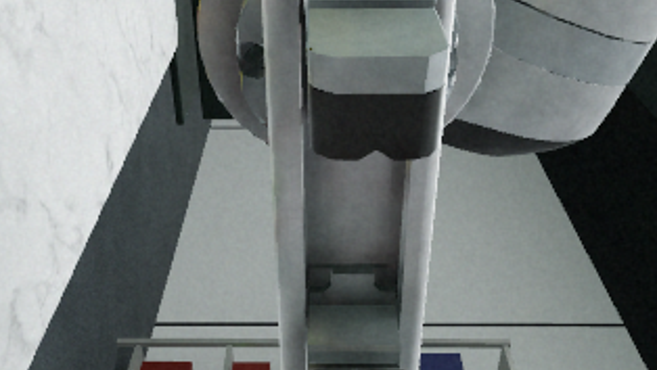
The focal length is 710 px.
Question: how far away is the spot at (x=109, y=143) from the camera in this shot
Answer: It's roughly 634 mm from the lens.

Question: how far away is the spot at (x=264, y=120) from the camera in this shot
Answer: It's roughly 206 mm from the lens.

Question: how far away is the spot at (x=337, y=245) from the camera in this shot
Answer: It's roughly 167 mm from the lens.

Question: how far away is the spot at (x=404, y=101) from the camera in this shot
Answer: It's roughly 89 mm from the lens.

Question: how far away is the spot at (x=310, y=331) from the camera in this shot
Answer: It's roughly 163 mm from the lens.

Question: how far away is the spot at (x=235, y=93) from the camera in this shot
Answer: It's roughly 220 mm from the lens.

